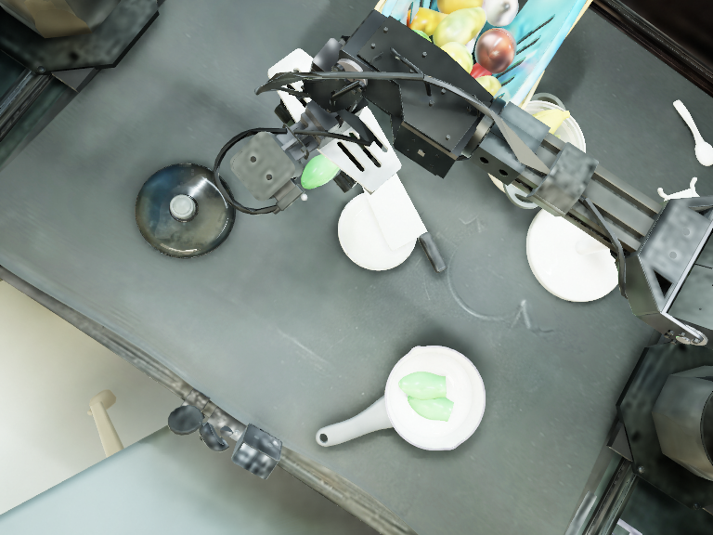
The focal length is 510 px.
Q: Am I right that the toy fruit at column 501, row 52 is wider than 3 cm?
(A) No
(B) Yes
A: B
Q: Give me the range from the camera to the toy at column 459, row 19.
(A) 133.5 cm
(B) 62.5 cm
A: B
